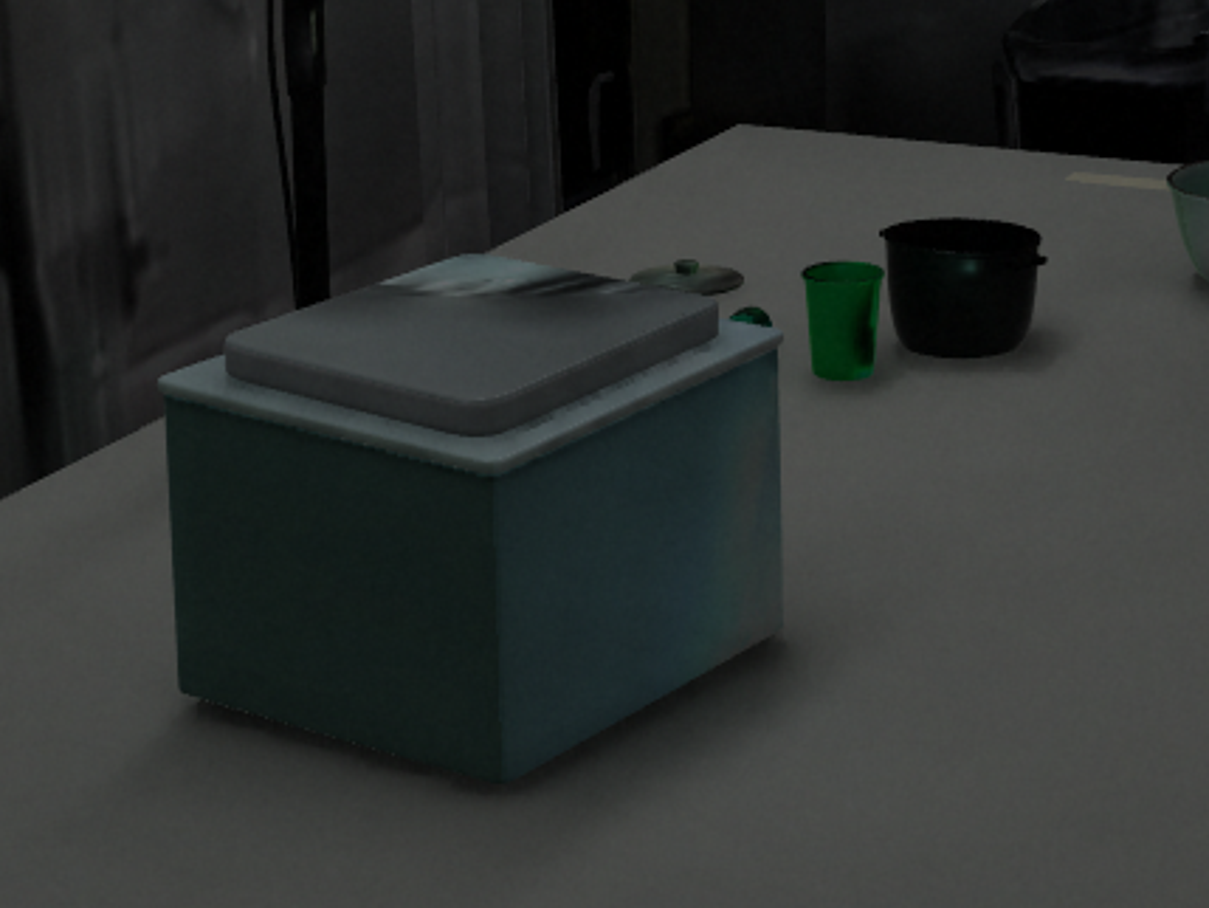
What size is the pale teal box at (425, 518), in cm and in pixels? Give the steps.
Real span ≈ 36.6 cm
Edges: (169, 518), (780, 518)
Apparent span = 780 - 169 = 611 px
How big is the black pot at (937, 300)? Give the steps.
Real span ≈ 10.9 cm
Edges: (888, 287), (1036, 287)
Apparent span = 1036 - 888 = 148 px
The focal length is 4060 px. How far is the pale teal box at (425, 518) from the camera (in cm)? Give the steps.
Distance from the camera = focal length · real span / apparent span = 4060 · 36.6 / 611 = 243.2 cm
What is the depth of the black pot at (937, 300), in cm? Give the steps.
Distance from the camera = focal length · real span / apparent span = 4060 · 10.9 / 148 = 299.0 cm
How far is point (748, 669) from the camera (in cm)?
239.4
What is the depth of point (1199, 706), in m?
2.318
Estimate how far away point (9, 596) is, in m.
2.555
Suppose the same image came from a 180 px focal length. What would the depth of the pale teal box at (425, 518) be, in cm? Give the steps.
Distance from the camera = focal length · real span / apparent span = 180 · 36.6 / 611 = 10.8 cm
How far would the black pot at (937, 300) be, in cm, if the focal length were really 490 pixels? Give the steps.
Distance from the camera = focal length · real span / apparent span = 490 · 10.9 / 148 = 36.1 cm
